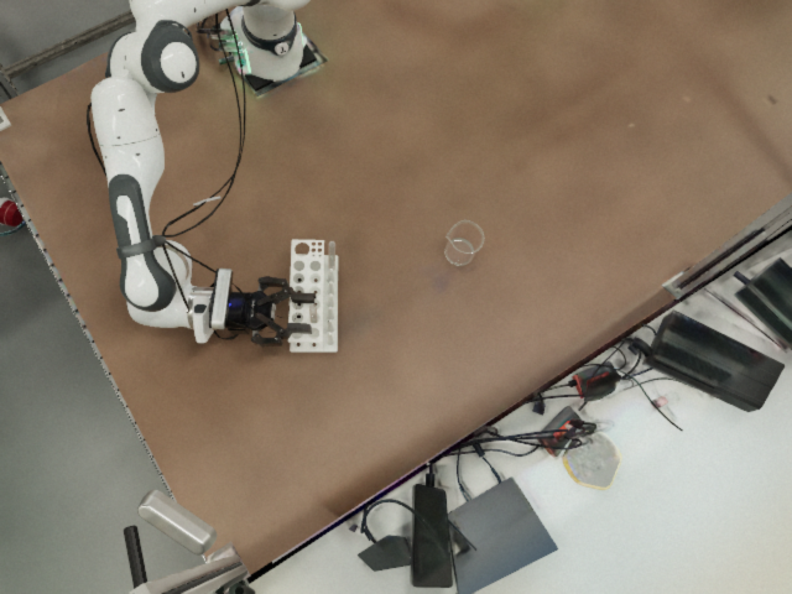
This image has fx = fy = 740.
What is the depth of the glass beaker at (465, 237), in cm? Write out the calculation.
Real size ≈ 10.9 cm
Edges: (448, 261), (476, 224)
Apparent size = sqrt((476 - 448)^2 + (261 - 224)^2) = 46 px
Depth = focal length * real size / apparent size = 740 * 10.9 / 46 = 175.3 cm
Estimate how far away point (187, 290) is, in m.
1.490
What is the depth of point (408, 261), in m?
1.684
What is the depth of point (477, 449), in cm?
156.5
